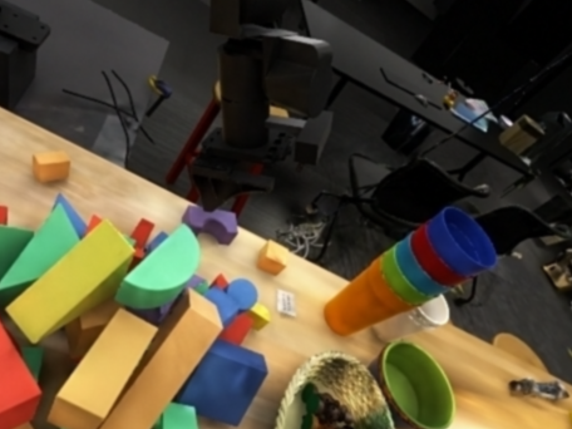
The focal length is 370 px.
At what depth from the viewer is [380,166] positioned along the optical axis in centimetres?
218.8

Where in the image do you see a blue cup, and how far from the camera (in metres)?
(455, 246), 0.424 metres

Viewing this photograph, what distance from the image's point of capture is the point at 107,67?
0.913 m

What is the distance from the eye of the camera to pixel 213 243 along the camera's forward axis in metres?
0.576

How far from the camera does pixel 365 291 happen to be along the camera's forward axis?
52.6 centimetres

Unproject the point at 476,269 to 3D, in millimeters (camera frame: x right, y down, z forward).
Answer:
(222, 65, 430)

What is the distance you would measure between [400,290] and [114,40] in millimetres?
960

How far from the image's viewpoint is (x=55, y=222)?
0.355 meters

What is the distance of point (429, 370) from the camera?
22.47 inches

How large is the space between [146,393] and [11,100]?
0.636m

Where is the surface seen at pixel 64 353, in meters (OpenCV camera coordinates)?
(-0.234, 0.148, 0.386)

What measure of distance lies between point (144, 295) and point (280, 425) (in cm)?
22.9

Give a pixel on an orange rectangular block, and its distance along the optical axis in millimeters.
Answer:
[148,403], 300 millimeters

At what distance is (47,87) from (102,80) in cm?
12.7

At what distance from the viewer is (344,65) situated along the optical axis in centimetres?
200.9

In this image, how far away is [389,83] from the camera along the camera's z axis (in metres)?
2.225

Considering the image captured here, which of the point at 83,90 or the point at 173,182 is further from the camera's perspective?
the point at 173,182

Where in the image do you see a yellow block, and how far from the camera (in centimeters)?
(92,270), 28.9 centimeters

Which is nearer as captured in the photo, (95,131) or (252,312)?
(252,312)

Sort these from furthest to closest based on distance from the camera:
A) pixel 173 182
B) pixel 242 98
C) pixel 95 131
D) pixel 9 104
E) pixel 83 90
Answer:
pixel 173 182, pixel 83 90, pixel 95 131, pixel 9 104, pixel 242 98
